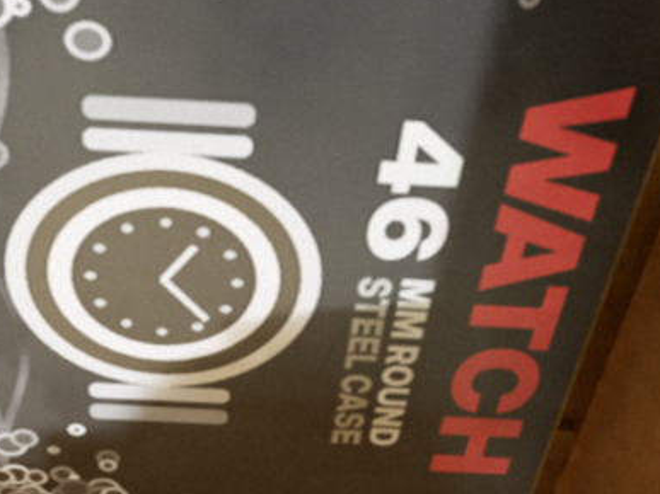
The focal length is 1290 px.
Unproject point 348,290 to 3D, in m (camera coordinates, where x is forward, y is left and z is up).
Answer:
(0.154, -0.002, -0.005)

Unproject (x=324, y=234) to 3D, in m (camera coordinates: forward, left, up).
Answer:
(0.147, 0.001, 0.001)

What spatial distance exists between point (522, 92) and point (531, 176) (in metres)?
0.011

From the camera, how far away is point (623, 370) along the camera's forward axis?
0.184 metres

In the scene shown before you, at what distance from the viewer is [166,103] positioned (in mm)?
134

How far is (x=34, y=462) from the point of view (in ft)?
0.569

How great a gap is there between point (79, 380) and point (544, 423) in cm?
6.1

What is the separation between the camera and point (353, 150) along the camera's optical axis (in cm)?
13.9

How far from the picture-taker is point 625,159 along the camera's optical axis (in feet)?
0.465

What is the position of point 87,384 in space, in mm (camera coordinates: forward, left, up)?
(163, 31, -18)

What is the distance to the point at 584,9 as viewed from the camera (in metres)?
0.129

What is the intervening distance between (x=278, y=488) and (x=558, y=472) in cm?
5.0

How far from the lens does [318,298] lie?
154 mm

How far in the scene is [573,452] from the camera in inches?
8.04

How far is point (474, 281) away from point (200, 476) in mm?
50

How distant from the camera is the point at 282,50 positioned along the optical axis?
0.427 ft
